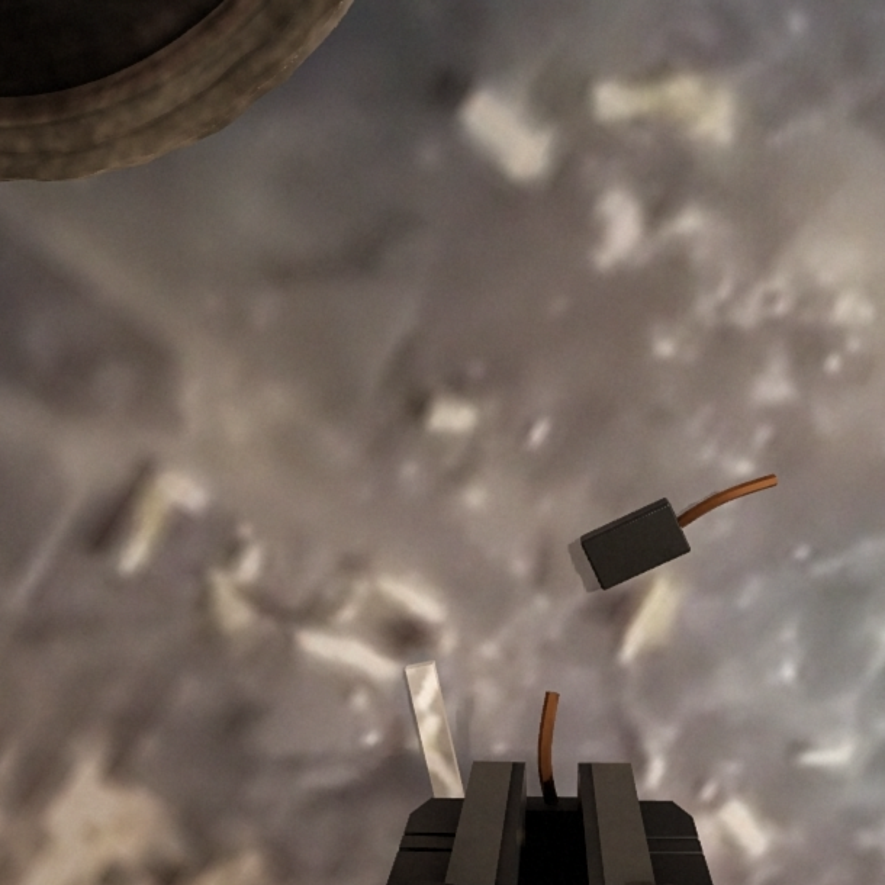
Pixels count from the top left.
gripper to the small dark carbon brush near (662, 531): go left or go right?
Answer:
For the small dark carbon brush near (662, 531), it's right.
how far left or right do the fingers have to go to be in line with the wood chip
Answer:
0.020 metres to the left or so.
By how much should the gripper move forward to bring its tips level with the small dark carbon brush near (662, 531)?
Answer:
0.029 metres or so.
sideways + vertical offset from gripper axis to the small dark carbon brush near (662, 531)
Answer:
In gripper coordinates, pointing the fingers straight at the small dark carbon brush near (662, 531) calls for a shift of 0.016 metres to the right and 0.036 metres up.
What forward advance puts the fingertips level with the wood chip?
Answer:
It's 0.032 metres.
